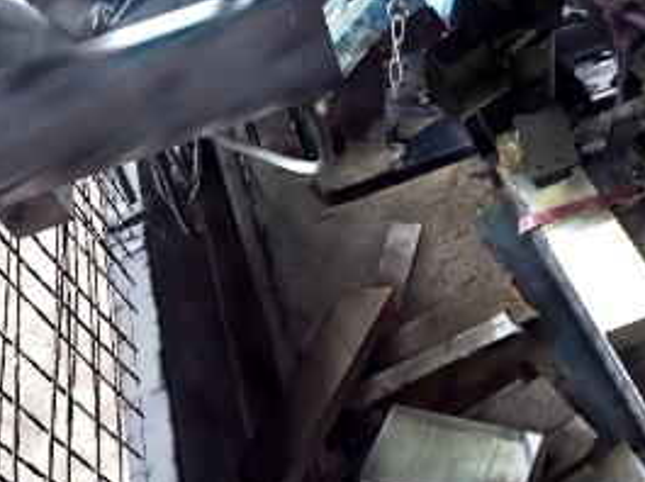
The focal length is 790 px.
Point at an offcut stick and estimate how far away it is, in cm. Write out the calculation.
Location: (422, 371)
Opposite edges: (335, 419), (522, 330)
Apparent size = √((522 - 335)² + (419 - 330)²) = 207 px
Physical size ≈ 18.1 cm
Depth = focal length × physical size / apparent size = 790 × 18.1 / 207 = 69.1 cm
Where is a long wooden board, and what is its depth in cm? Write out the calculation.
Location: (349, 329)
Opposite edges: (292, 373), (345, 402)
Apparent size = √((345 - 292)² + (402 - 373)²) = 60 px
Physical size ≈ 5.5 cm
Depth = focal length × physical size / apparent size = 790 × 5.5 / 60 = 72.4 cm
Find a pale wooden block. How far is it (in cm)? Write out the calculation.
Location: (612, 283)
Opposite edges: (579, 294), (642, 258)
Apparent size = √((642 - 579)² + (294 - 258)²) = 73 px
Physical size ≈ 7.2 cm
Depth = focal length × physical size / apparent size = 790 × 7.2 / 73 = 77.9 cm
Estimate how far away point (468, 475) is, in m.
0.61
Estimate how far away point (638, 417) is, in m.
0.70
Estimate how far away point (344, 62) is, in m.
0.92
